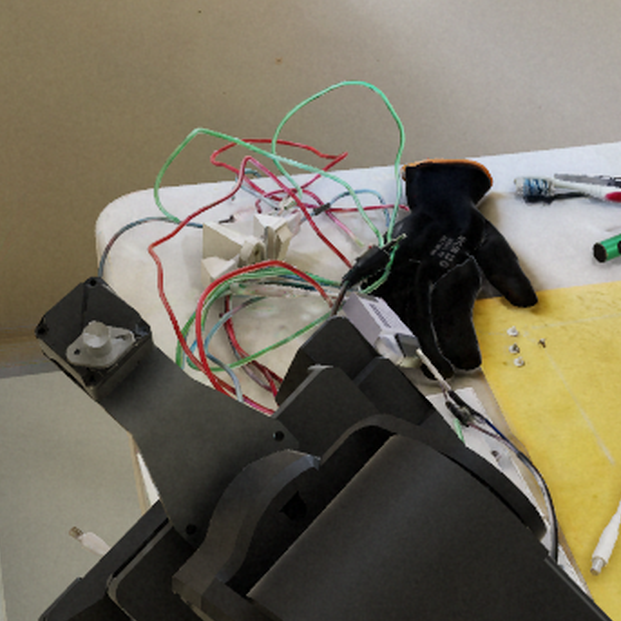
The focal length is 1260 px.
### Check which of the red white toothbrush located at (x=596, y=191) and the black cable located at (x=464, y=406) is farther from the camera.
red white toothbrush

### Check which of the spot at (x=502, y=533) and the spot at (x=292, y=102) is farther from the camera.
spot at (x=292, y=102)

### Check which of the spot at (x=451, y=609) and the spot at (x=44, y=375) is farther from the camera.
spot at (x=44, y=375)

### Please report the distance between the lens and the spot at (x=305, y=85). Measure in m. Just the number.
1.64

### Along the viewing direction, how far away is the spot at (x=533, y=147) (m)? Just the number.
1.80

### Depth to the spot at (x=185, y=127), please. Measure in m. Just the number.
1.64

